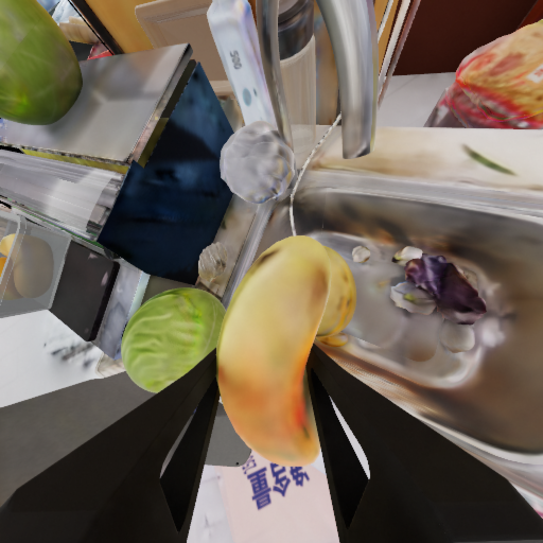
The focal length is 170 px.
Q: distance between the steel tap @ (340, 25) and the crumpled plastic bag @ (256, 163) (mm)? Answer: approximately 187 mm
How far is the yellow curved fruit @ (267, 304) from where the picture was taken (mm)? Answer: approximately 69 mm
distance from camera to the spot at (474, 451) (mm)? Answer: approximately 198 mm
